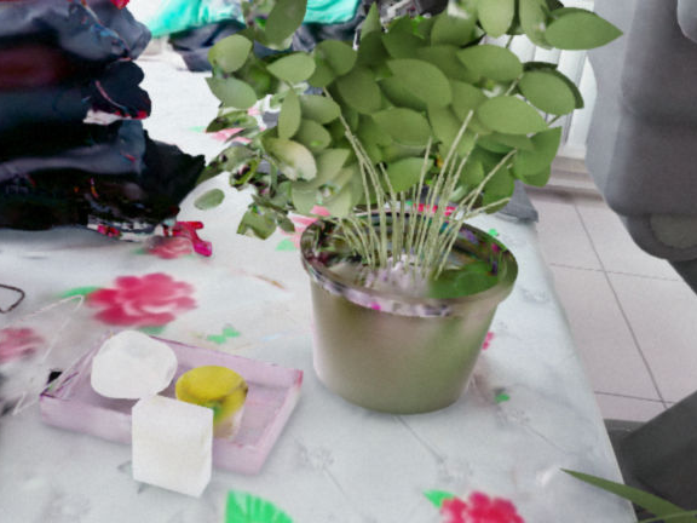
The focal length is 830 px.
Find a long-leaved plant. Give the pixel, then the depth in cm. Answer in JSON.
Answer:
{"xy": [657, 504], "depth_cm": 69.9}

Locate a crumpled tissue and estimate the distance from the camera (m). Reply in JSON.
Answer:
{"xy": [142, 372], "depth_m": 0.744}

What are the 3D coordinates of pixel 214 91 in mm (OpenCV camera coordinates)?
(-104, -133, 644)

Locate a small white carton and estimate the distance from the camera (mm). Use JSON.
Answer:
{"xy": [160, 447], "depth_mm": 667}

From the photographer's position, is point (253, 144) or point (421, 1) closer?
point (253, 144)

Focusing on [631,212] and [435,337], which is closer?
[435,337]

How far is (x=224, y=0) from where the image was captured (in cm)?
204.6

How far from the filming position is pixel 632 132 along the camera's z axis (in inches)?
43.74

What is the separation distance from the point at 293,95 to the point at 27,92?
1.620ft

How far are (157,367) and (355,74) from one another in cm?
31.9

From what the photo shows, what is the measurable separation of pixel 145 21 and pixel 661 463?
60.97 inches

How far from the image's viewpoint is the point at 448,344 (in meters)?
0.756

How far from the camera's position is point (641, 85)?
103.7 cm

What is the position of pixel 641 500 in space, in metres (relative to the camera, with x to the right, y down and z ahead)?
(0.247, 0.202, 0.699)

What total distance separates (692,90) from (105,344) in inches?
29.90

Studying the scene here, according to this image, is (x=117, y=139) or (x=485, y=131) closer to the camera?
(x=485, y=131)

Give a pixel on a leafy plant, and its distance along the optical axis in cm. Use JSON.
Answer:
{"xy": [389, 325], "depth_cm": 73.7}

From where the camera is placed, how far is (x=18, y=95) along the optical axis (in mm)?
1004

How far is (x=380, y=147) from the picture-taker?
2.586 feet

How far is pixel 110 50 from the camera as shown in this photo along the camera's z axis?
101.7cm

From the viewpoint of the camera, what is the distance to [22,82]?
99.8 cm
